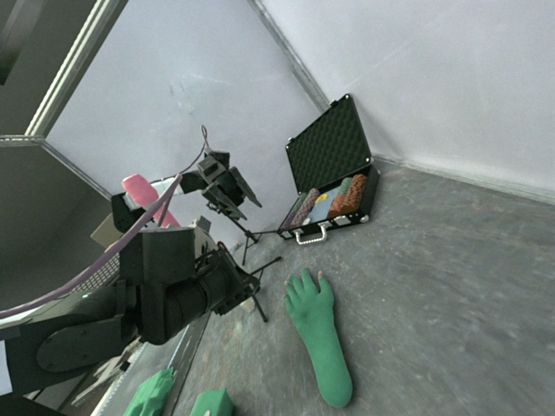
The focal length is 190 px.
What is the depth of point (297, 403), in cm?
24.5
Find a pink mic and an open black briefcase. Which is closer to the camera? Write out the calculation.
Pink mic: at (143, 194), depth ≈ 39.4 cm
Open black briefcase: at (323, 141), depth ≈ 62.8 cm
Comparison: 39.4 < 62.8
Closer to the camera: pink mic
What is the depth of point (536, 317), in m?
0.17
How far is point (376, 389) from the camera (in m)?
0.20
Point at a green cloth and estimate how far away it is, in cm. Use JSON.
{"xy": [146, 404], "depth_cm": 41.2}
